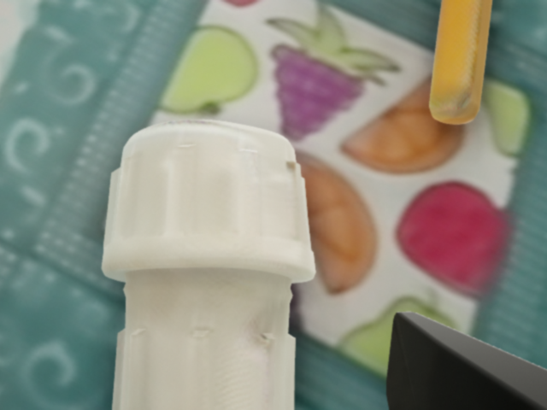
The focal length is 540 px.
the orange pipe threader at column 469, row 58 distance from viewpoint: 12.1 cm
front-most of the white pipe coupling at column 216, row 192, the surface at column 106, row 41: the white pipe coupling at column 216, row 192
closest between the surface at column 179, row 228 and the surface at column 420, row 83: the surface at column 179, row 228
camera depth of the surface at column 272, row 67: 14.1 cm
